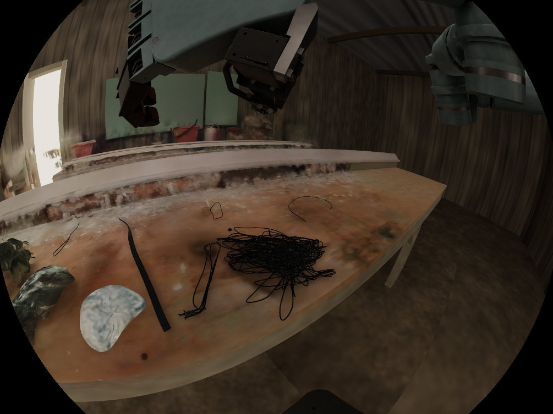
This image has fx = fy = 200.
Input: Between the spot at pixel (316, 249) and the blue white scrap @ (100, 312), which is at greater depth?
Output: spot at pixel (316, 249)
Input: am i right that the black strip @ (152, 297) is further from camera than the spot at pixel (140, 72)
Output: yes
Input: How far is the tied black strands @ (187, 314) from where the picture was taken, in millimeters? Digits only.
Output: 176
Input: What distance separates the spot at pixel (202, 15) from the camera, in millimeters? Digits only.
Output: 60
Input: distance from camera to the spot at pixel (229, 71), in millimeters? Digits only.
Output: 88
